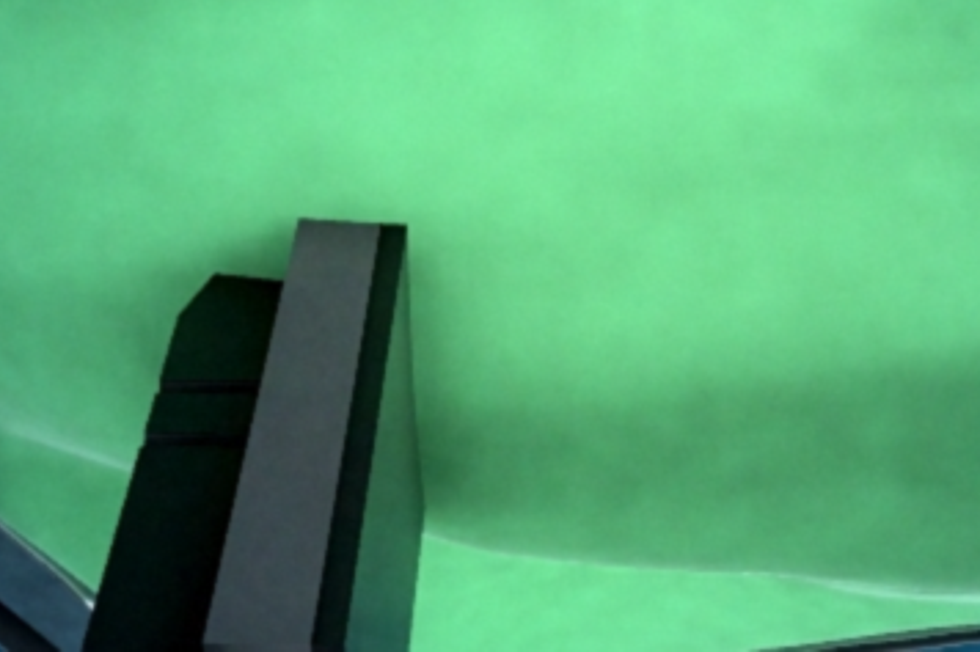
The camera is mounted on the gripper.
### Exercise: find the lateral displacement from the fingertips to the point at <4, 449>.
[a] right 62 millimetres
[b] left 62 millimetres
b

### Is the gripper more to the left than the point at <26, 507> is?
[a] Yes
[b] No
b

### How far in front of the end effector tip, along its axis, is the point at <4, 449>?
14 millimetres

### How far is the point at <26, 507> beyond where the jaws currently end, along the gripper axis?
15 millimetres

